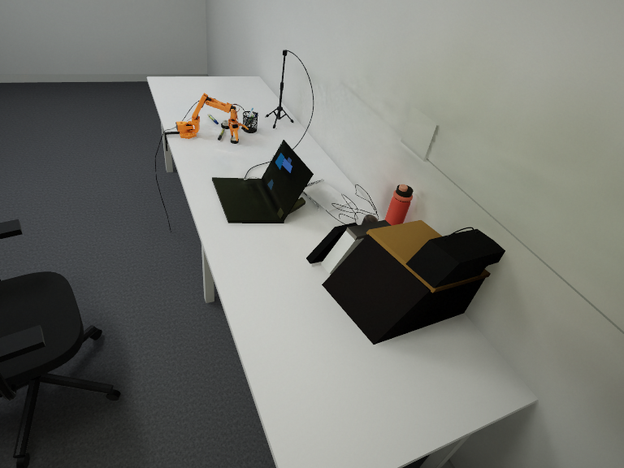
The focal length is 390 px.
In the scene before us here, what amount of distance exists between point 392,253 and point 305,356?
441mm

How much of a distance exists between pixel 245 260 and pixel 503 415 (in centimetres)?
100.0

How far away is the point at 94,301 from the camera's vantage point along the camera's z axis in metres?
2.146

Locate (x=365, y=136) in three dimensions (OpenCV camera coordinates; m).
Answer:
(0.255, -0.465, 1.878)

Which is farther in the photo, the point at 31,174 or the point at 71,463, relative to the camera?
the point at 31,174

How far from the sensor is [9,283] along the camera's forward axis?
5.195 feet

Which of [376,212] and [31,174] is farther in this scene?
[31,174]

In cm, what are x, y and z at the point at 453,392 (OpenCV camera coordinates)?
(43.7, 48.8, 121.1)

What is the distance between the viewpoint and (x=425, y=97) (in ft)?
4.821

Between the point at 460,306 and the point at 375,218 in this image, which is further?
the point at 375,218

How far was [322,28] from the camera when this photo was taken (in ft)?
6.800

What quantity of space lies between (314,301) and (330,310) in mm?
67

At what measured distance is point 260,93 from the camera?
2.823 meters

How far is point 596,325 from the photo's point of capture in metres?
1.032

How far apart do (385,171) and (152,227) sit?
1690mm

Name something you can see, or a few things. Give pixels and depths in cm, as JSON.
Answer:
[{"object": "laptop", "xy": [239, 207], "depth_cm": 174.0}]

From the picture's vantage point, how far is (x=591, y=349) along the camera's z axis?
1055mm

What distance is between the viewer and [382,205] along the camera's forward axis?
1.842 meters
